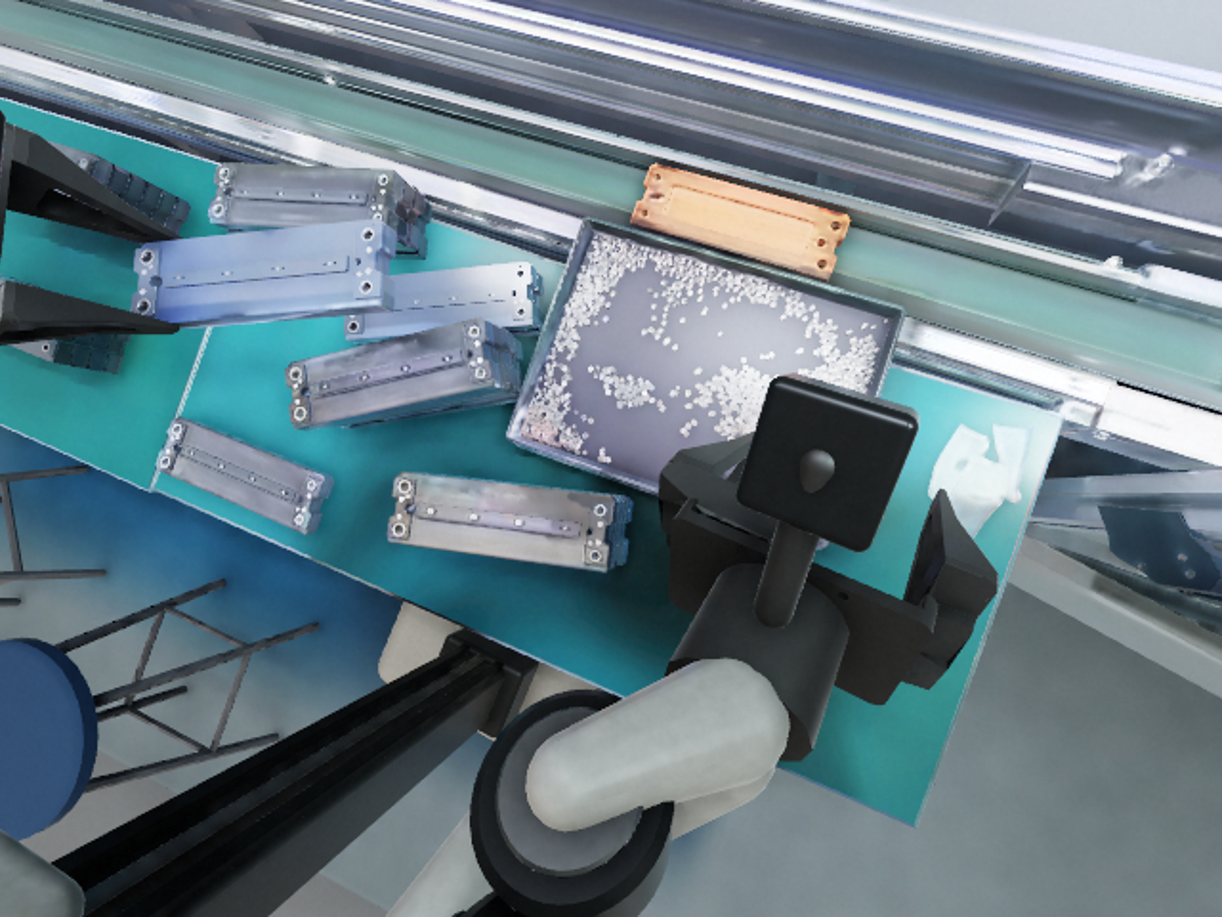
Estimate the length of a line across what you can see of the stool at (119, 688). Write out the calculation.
Actual size ≈ 30.4 cm
Opposite edges: (96, 628), (152, 775)
Apparent size = √((152 − 96)² + (775 − 628)²) = 157 px
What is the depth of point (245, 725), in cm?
131.1
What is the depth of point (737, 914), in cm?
111.3
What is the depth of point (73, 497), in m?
1.430
